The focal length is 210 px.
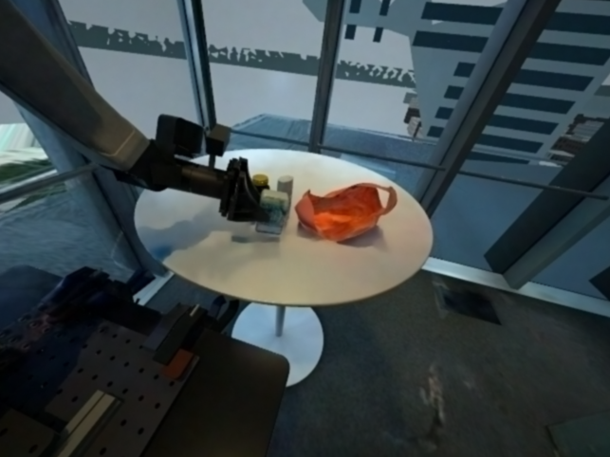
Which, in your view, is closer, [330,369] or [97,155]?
[97,155]

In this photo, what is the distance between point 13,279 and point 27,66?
0.454m

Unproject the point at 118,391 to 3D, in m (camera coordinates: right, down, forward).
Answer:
(-0.251, 0.217, 0.271)

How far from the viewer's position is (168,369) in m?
0.282

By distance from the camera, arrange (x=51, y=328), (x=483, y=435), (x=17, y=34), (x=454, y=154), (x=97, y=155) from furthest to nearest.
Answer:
(x=454, y=154)
(x=483, y=435)
(x=51, y=328)
(x=97, y=155)
(x=17, y=34)

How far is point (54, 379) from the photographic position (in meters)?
0.270

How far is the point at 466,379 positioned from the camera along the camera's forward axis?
133.2 centimetres

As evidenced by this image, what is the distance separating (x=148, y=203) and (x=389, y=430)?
58.39 inches

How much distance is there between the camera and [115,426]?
0.246m

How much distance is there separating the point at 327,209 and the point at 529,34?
143.0cm

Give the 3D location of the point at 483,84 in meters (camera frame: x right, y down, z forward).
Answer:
(1.094, -0.891, 1.360)

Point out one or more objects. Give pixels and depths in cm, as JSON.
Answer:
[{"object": "container", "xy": [272, 199], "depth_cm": 42.5}, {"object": "orange-red bag", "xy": [327, 218], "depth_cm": 61.3}]

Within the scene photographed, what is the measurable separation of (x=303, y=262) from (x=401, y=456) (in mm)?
1241

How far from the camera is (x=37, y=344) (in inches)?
11.70

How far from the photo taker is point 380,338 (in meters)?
1.457

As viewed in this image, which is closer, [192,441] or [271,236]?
[192,441]

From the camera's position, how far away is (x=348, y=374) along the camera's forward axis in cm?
125.8

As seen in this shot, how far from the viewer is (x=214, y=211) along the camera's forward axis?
1.870 feet
